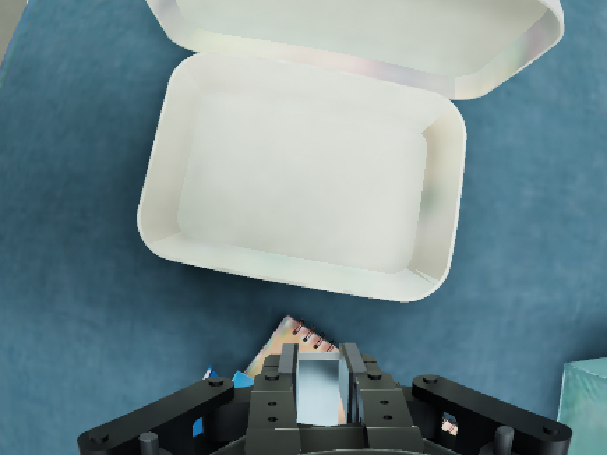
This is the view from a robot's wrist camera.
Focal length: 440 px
Input: Is the cream container located at column 332, row 53 at less than 10cm from the camera? (Y/N)
Output: N
Input: is the spot at column 196, row 253 further away than 60cm from cam
(Y/N)
Output: N
Input: Find which of the spot at column 604, row 256 and the spot at column 297, row 278 lies farther from the camera.
Output: the spot at column 604, row 256
Input: Please determine how far apart the spot at column 261, row 306 and the spot at column 67, row 109 are.
Output: 20cm
Input: Tell me how far into the scene the spot at column 67, row 109 sits, measured from the camera.
Output: 28cm
Input: Checking: how far is the spot at column 518, row 91 from my camera right now?
Output: 29cm
